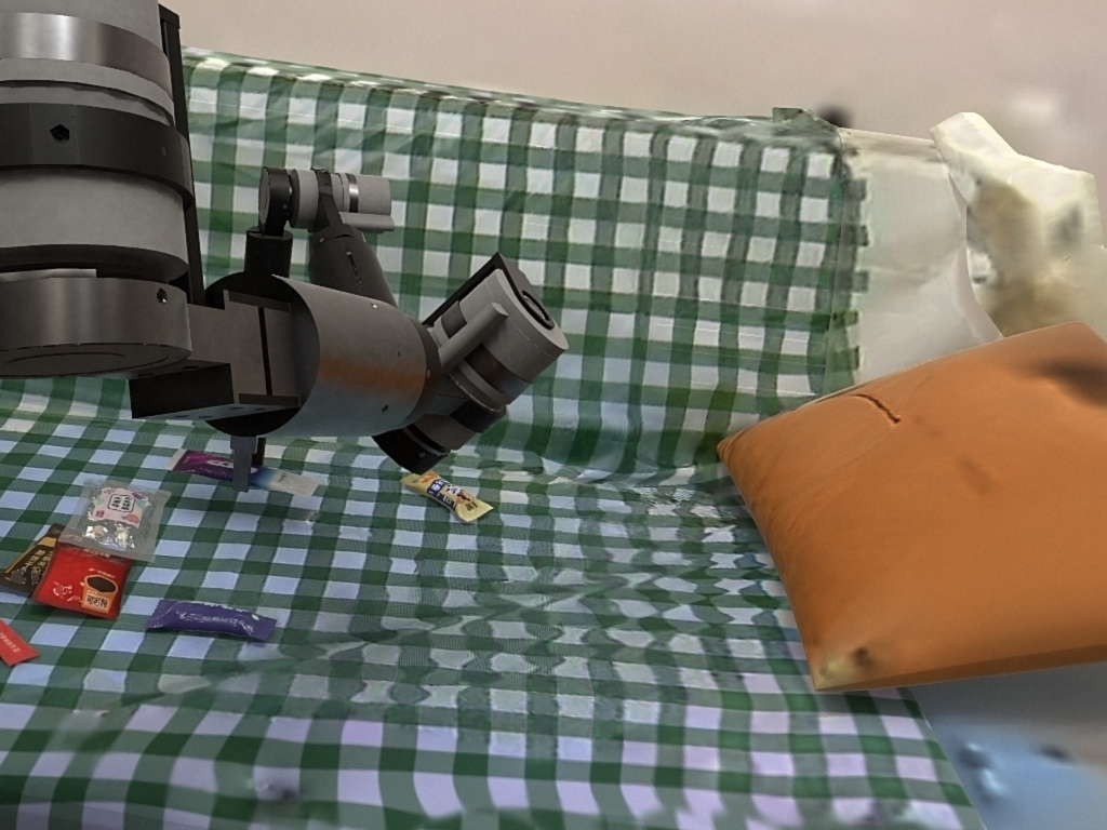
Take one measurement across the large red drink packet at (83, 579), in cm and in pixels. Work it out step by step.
Physical size ≈ 7.0 cm
Edges: (46, 568), (124, 592)
Apparent size = √((124 − 46)² + (592 − 568)²) = 82 px
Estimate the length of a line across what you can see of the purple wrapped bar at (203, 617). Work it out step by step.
Physical size ≈ 11.0 cm
Edges: (152, 612), (275, 626)
Apparent size = √((275 − 152)² + (626 − 612)²) = 124 px
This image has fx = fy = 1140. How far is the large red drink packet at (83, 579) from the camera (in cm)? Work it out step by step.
Distance from the camera = focal length × physical size / apparent size = 1140 × 7.0 / 82 = 97.3 cm
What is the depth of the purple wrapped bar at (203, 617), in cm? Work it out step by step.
Distance from the camera = focal length × physical size / apparent size = 1140 × 11.0 / 124 = 101.1 cm
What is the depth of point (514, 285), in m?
0.815
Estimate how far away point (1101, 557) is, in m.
1.003
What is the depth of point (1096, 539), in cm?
101.6
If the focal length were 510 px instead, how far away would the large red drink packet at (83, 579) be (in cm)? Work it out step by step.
Distance from the camera = focal length × physical size / apparent size = 510 × 7.0 / 82 = 43.5 cm
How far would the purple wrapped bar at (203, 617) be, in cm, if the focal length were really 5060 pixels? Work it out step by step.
Distance from the camera = focal length × physical size / apparent size = 5060 × 11.0 / 124 = 448.9 cm
